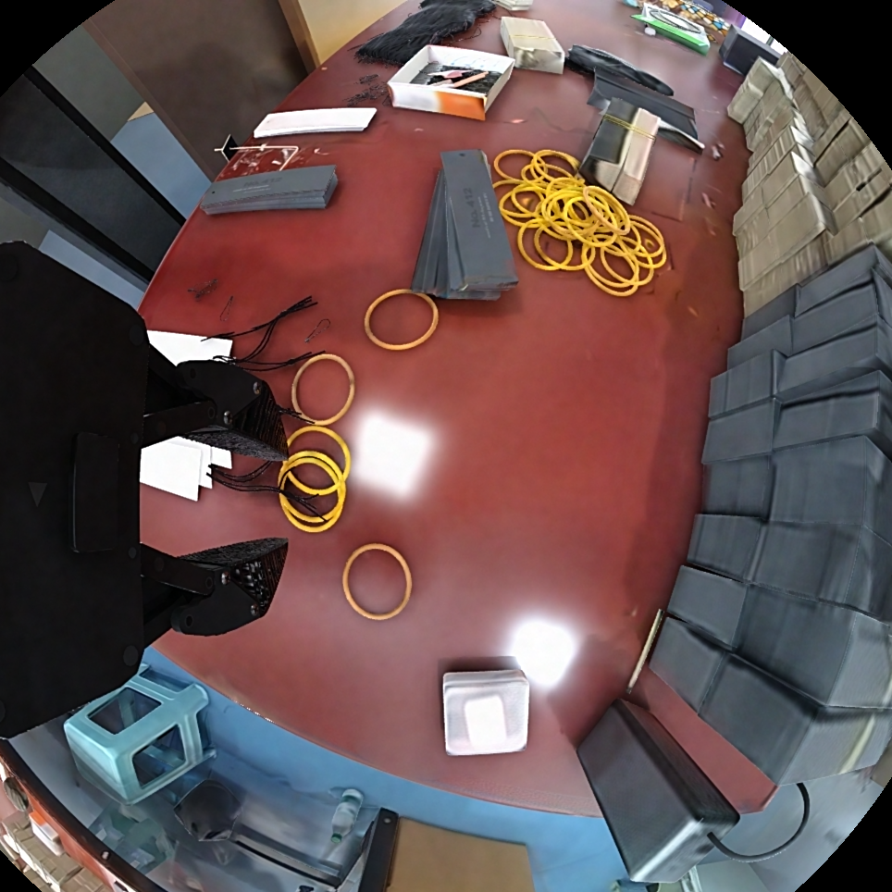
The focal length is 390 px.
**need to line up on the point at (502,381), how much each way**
right: 12 cm, up: 7 cm

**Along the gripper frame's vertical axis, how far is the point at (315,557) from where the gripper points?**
down: 4 cm

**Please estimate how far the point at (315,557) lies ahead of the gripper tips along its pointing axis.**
5 cm

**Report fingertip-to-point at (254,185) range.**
27 cm

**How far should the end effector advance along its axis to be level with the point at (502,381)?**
5 cm

